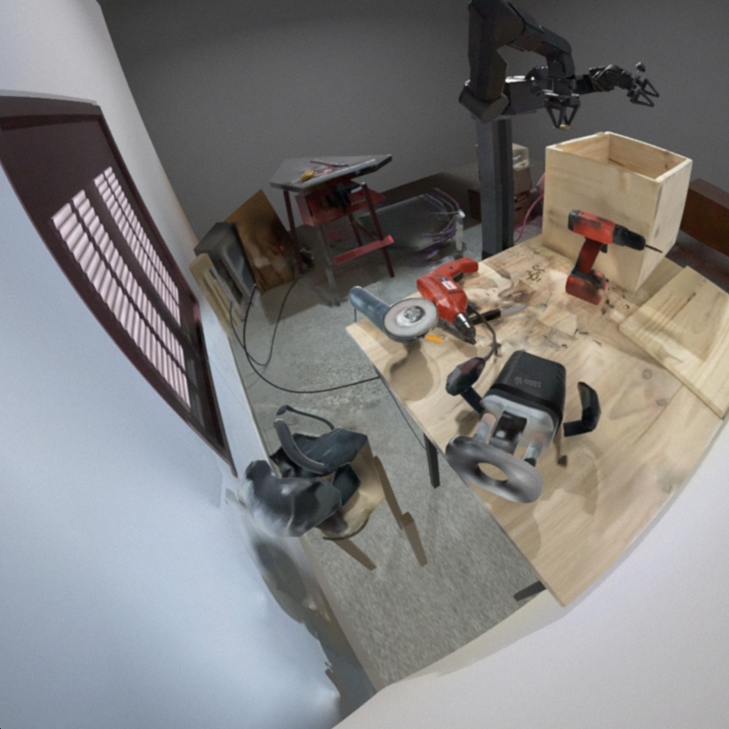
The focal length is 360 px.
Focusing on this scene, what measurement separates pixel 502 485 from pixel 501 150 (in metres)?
1.226

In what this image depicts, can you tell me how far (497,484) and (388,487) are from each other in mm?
529

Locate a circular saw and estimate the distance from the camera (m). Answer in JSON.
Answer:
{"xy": [283, 503], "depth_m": 0.745}

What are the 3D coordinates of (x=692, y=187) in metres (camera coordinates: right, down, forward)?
(2.052, -1.086, 1.386)

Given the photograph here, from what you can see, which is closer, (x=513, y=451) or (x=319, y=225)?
(x=513, y=451)

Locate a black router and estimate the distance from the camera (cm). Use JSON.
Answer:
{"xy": [538, 408], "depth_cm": 54.5}

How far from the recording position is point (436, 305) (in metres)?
0.842

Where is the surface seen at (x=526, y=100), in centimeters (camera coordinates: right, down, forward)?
(53.1, -85.8, 87.4)

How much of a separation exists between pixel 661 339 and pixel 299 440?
0.929 m

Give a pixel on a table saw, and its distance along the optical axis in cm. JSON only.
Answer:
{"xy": [340, 190], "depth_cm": 194.8}

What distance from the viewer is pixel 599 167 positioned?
26.75 inches

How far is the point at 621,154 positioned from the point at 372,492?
4.546 ft

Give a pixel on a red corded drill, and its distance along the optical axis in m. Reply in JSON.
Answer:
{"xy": [436, 286], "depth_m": 0.882}

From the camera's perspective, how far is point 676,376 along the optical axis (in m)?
0.604

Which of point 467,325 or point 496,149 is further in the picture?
point 496,149

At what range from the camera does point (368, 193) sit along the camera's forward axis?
2.008 meters

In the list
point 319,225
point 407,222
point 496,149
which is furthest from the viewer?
point 407,222

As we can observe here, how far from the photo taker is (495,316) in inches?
33.06

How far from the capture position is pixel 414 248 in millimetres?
2395

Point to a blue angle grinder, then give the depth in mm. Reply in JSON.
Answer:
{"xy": [414, 314], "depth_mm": 758}

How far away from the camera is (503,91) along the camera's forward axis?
83.1 centimetres

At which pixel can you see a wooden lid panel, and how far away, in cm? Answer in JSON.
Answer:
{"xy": [719, 342], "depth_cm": 60.0}

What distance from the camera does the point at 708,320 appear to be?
2.132 feet
